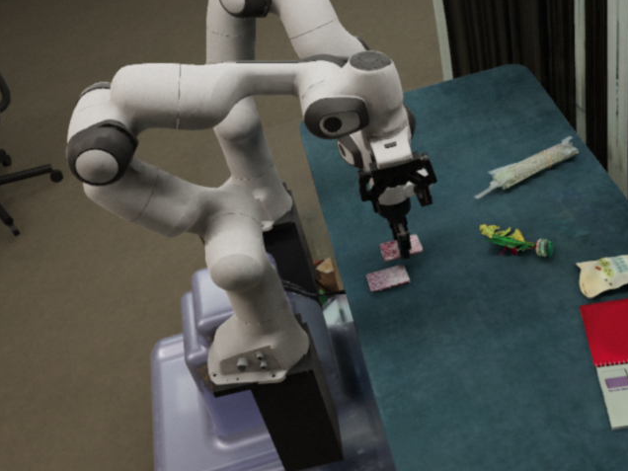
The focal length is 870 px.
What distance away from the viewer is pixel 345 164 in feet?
7.777

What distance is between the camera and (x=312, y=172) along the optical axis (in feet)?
7.797

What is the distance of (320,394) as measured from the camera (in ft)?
6.254

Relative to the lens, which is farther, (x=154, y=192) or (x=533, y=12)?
(x=533, y=12)

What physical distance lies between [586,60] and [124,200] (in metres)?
1.592

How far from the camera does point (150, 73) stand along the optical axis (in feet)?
4.699

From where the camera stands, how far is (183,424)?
7.501ft

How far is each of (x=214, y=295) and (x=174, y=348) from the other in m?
0.494

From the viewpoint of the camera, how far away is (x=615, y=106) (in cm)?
215.8

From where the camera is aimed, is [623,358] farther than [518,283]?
No

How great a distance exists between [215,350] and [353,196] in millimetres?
610

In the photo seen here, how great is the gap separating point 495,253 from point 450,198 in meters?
0.235

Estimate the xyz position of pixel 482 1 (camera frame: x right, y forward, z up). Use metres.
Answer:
(0.523, 2.661, 0.728)

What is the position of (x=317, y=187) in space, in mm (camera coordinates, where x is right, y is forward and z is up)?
(9, 2321, 129)

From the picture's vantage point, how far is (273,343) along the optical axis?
70.75 inches

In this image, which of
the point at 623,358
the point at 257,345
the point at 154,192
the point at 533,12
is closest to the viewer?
the point at 154,192

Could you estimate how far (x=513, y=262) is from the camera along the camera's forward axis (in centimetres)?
194.8

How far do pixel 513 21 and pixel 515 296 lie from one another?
1.106 metres

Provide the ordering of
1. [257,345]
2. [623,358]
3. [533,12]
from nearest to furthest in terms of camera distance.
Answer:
1. [623,358]
2. [257,345]
3. [533,12]

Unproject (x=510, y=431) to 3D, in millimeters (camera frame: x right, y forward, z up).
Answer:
(369, 1622, -368)

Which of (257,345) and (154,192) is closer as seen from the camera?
(154,192)

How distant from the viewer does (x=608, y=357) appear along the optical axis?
1.684 m

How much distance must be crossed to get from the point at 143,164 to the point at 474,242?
2.721 ft
